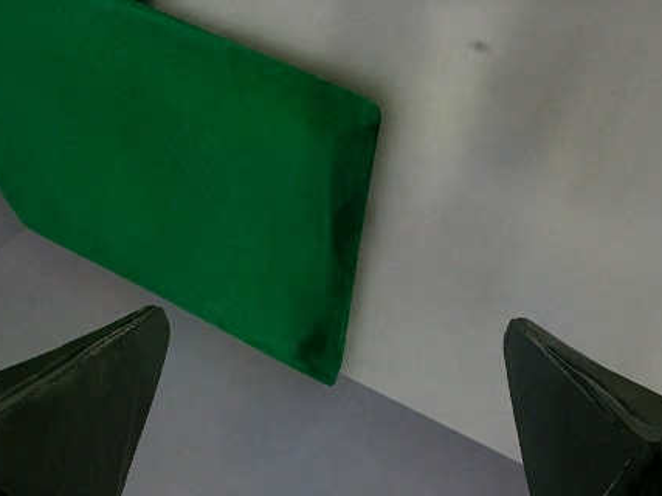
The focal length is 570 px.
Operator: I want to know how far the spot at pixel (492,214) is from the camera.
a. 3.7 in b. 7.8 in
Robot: b
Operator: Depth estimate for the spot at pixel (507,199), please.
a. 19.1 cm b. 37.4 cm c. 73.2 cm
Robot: a
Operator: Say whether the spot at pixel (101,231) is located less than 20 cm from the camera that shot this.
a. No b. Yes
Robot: a
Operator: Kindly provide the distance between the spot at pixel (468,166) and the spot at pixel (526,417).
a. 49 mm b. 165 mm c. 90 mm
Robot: c
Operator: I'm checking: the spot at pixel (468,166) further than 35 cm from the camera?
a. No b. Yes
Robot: a
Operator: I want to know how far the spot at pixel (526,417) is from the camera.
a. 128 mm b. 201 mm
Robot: a
